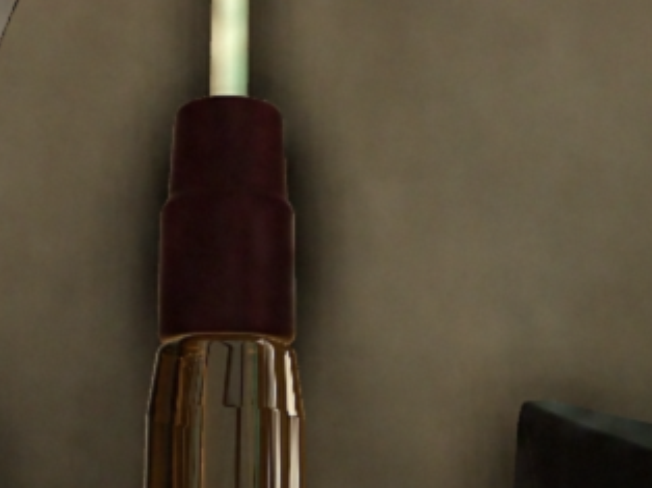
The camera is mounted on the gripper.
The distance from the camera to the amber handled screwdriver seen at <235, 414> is 12 cm.
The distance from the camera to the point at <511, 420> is 13 cm.
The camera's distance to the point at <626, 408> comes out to 13 cm.
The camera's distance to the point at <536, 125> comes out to 14 cm.
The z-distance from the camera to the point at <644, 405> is 13 cm.
